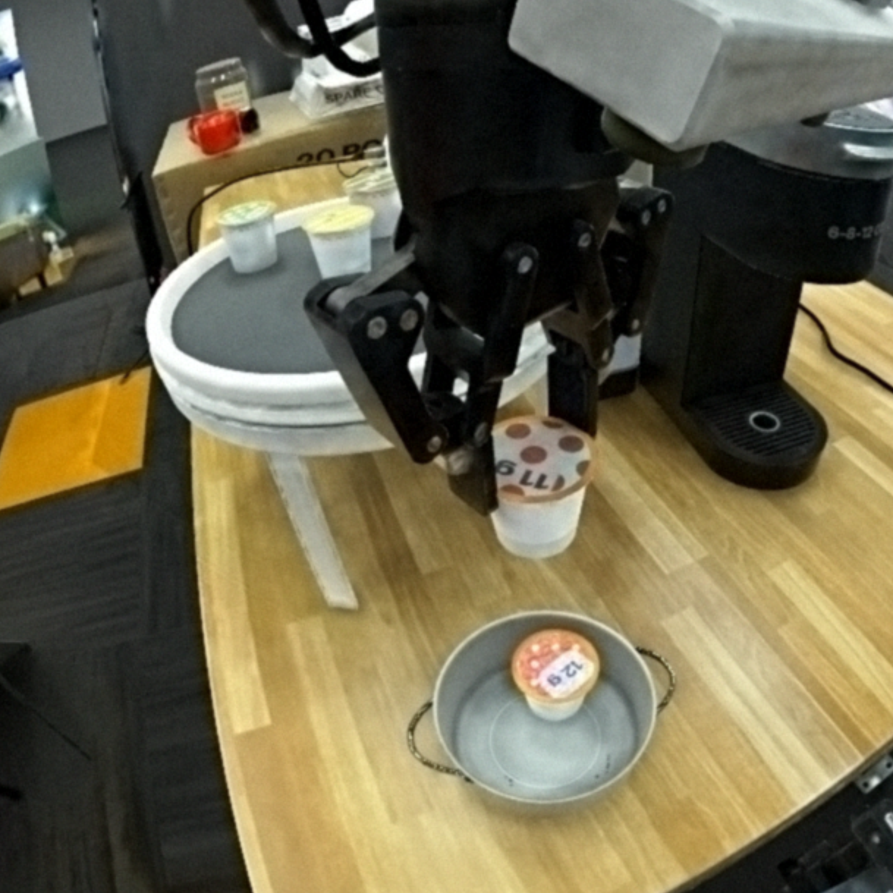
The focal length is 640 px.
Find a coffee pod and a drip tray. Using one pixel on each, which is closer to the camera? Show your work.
Coffee pod: at (553, 497), depth ≈ 23.0 cm
Drip tray: at (744, 423), depth ≈ 54.9 cm
Depths: 23.0 < 54.9
Closer to the camera: coffee pod
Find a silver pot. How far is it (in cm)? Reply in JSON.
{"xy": [591, 752], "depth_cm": 33.7}
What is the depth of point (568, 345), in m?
0.247
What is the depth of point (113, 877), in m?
0.715
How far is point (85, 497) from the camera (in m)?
1.510
